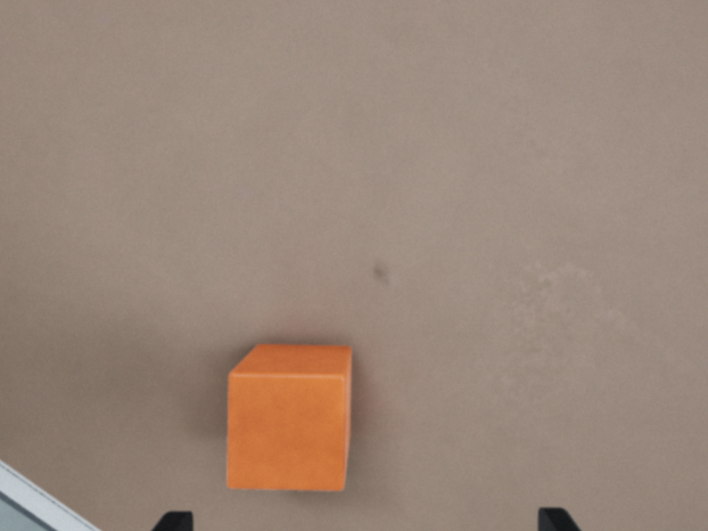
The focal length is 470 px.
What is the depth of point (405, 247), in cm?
24.5
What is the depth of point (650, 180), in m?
0.244
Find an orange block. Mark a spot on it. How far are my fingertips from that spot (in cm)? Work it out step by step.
Where the fingertips would meet: pixel (366, 517), depth ≈ 12.8 cm
Orange block: pixel (281, 423), depth ≈ 19.5 cm
Ahead = object depth − fingertip depth = 19.5 − 12.8 = 6.7 cm
Right of the fingertips ≈ -3.6 cm
Down from the fingertips ≈ 0.2 cm
Distance = √(ahead² + right² + down²) = √(6.7² + (-3.6)² + 0.2²) = 7.6 cm
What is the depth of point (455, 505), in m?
0.246
